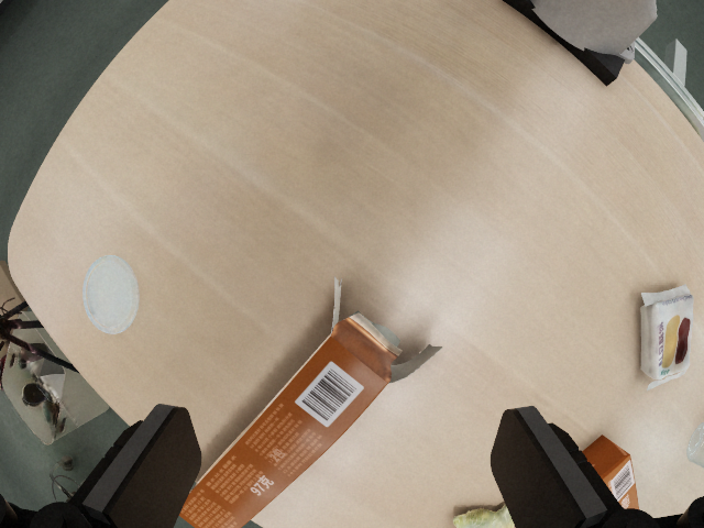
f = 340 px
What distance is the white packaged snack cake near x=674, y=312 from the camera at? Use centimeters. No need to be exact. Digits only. 23
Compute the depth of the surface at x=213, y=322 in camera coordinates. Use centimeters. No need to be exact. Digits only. 26
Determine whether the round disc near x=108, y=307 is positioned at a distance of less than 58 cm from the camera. Yes
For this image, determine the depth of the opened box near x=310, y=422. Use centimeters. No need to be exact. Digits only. 21
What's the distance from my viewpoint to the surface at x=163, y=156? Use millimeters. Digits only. 272
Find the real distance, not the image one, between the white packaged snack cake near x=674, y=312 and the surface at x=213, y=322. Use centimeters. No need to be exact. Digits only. 44
